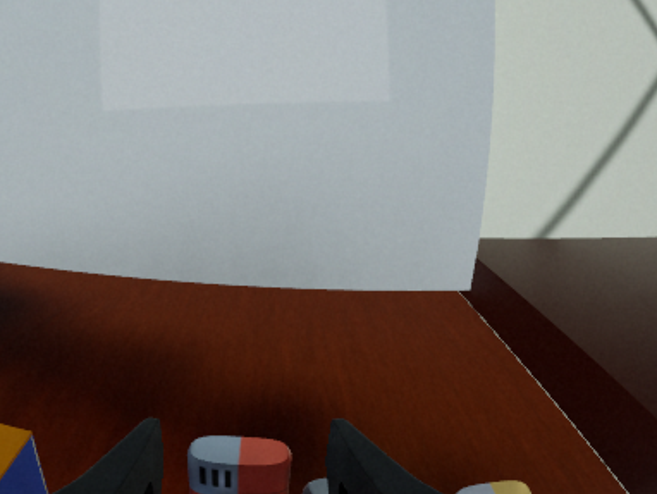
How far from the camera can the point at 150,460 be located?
8.4 centimetres

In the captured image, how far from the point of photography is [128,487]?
67 millimetres

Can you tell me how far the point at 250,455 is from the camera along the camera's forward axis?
10.6 centimetres

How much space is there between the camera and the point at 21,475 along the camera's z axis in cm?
9.9

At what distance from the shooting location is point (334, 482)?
0.096m

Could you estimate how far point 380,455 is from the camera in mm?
82
